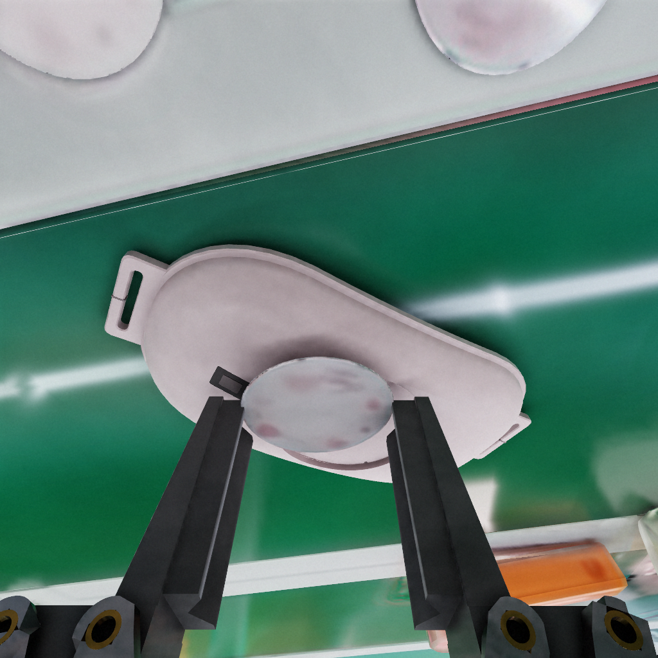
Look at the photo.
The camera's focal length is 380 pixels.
Compute the depth of the spotted round disc at pixel [333, 407] in camera coordinates.
A: 4.8 in
B: 9.3 in
-> A: 4.8 in
Give the 3D distance separating the spotted round disc at pixel [333, 407] and the point at [412, 336].
A: 1.5 in
B: 0.3 in
C: 0.7 in
-> A: 1.5 in
What is the depth value of the point at [437, 266]?
A: 3.7 in
B: 5.6 in
-> B: 5.6 in
Does the point at [640, 117] sit beyond the 2 in mark from the camera?
A: Yes
B: No
-> A: Yes
Which object has the greater depth, the point at [204, 123] or the point at [472, 299]?
A: the point at [472, 299]
B: the point at [204, 123]
-> A: the point at [472, 299]
How much distance lies between the point at [640, 117] and the point at [204, 123], point to point?
A: 5.0 in
B: 1.2 in
C: 2.4 in
D: 10.5 in
-> A: 5.0 in
How far from the camera would you say the point at [157, 594] is?
A: 1.1 in
B: 1.8 in
C: 3.1 in
-> C: 3.1 in
